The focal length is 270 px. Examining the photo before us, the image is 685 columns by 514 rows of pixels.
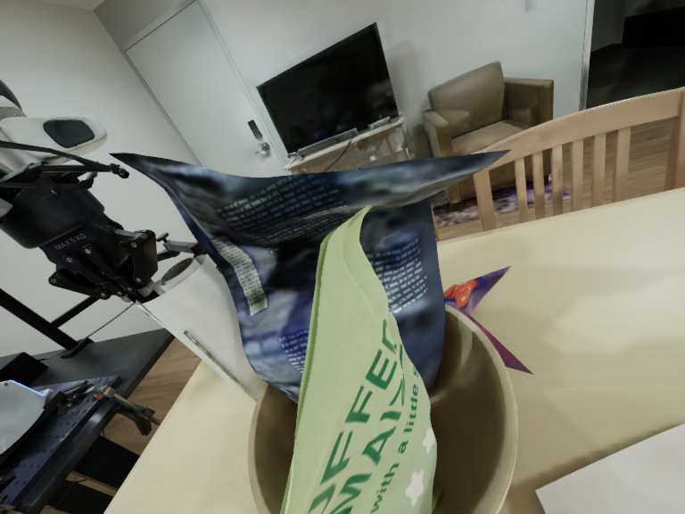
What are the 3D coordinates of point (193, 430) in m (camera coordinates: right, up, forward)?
(-0.272, -0.316, 0.486)

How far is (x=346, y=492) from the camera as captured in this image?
0.146m

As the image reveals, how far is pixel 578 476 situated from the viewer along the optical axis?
0.243 m

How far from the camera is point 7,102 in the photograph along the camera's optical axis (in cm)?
23.2

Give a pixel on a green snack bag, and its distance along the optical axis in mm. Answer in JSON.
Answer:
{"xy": [379, 462], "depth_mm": 170}

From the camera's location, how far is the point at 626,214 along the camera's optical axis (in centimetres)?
49.5

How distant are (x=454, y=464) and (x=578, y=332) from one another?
0.820 feet

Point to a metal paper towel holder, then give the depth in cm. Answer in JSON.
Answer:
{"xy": [224, 369], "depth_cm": 35.9}

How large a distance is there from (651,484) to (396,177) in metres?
0.339

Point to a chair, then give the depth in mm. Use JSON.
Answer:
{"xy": [579, 123], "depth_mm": 675}

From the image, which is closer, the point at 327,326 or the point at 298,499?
the point at 298,499

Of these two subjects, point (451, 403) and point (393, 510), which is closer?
point (393, 510)

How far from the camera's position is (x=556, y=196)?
0.768 metres

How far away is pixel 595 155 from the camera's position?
2.294 feet

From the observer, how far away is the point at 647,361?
0.313 meters

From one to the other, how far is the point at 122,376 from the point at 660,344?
3.373 ft

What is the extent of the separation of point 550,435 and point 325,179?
14.40 inches

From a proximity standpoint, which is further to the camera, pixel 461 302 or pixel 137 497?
pixel 137 497

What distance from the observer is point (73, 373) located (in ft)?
2.592

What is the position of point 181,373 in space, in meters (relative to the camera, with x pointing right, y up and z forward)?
(-1.139, -0.823, 1.884)
